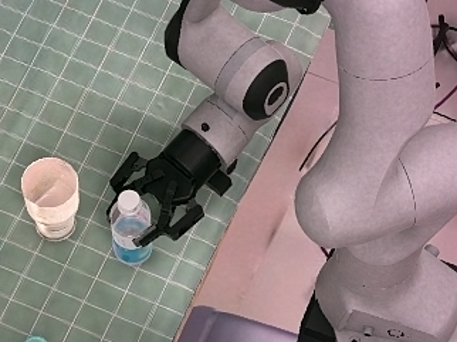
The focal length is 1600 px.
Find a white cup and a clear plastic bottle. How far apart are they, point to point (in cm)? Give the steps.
White cup: at (53, 189), depth ≈ 228.2 cm
Clear plastic bottle: at (124, 253), depth ≈ 225.0 cm
Gap in the image plane ≈ 13.7 cm
Depth gap = 228.2 - 225.0 = 3.2 cm
Total distance = √(gap in the image plane² + depth gap²) = √(13.7² + 3.2²) = 14.1 cm
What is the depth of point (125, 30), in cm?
245.2
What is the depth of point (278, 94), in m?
2.164
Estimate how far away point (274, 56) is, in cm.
213.7
